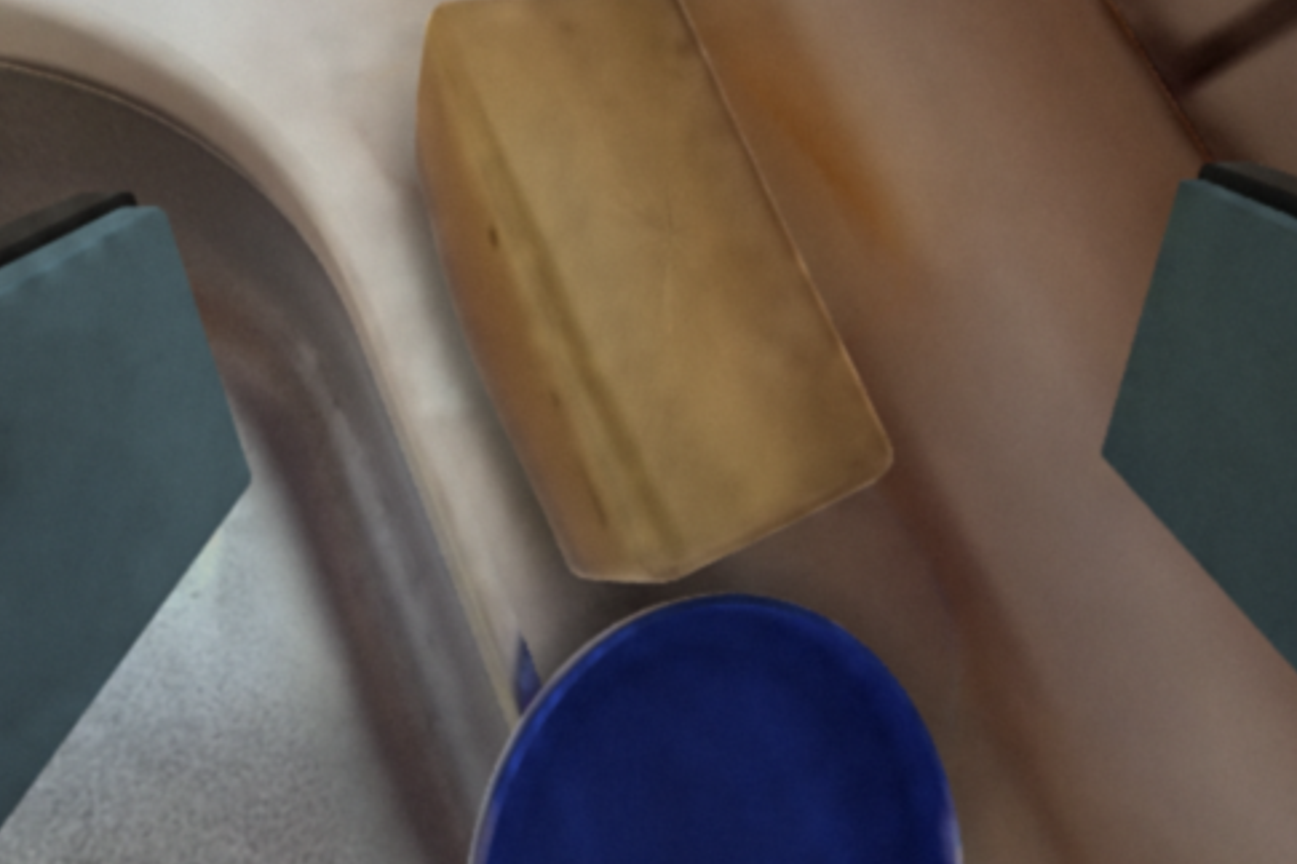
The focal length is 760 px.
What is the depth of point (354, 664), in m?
0.235
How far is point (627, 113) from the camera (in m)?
0.120
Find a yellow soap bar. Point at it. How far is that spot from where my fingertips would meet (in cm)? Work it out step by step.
Where the fingertips would meet: pixel (674, 341), depth: about 6.9 cm
Yellow soap bar: pixel (624, 167), depth: about 11.7 cm
Ahead = object depth - fingertip depth = 11.7 - 6.9 = 4.8 cm
Right of the fingertips: about -0.7 cm
Down from the fingertips: about -2.6 cm
Straight-line distance = sqrt(ahead^2 + right^2 + down^2) = sqrt(4.8^2 + (-0.7)^2 + (-2.6)^2) = 5.5 cm
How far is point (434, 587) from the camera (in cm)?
19.7
